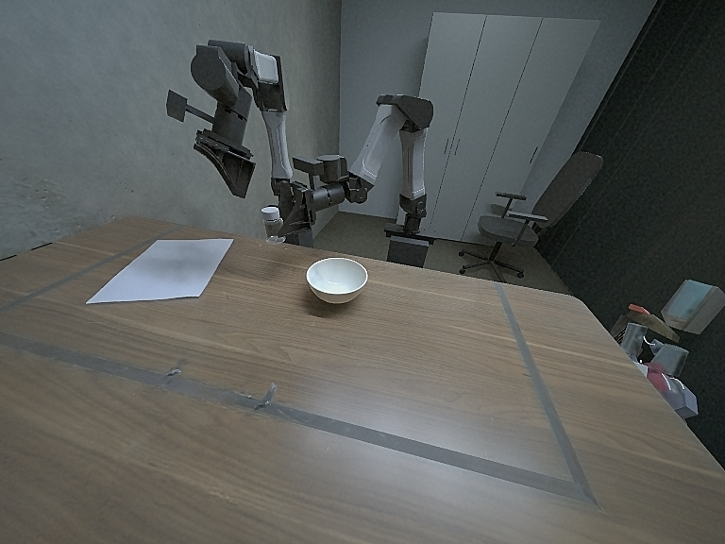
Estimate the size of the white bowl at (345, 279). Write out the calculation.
Real size ≈ 13.8 cm
Opposite edges: (307, 280), (367, 280)
Size in pixels = 367 − 307 = 60 px
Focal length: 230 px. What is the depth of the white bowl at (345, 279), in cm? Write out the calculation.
Distance = focal length × real size / size in pixels = 230 × 13.8 / 60 = 52.9 cm
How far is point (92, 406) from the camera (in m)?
0.33
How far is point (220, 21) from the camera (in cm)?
102.8
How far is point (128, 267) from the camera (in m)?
0.58
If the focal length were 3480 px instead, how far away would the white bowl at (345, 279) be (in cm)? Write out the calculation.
Distance = focal length × real size / size in pixels = 3480 × 13.8 / 60 = 800.4 cm
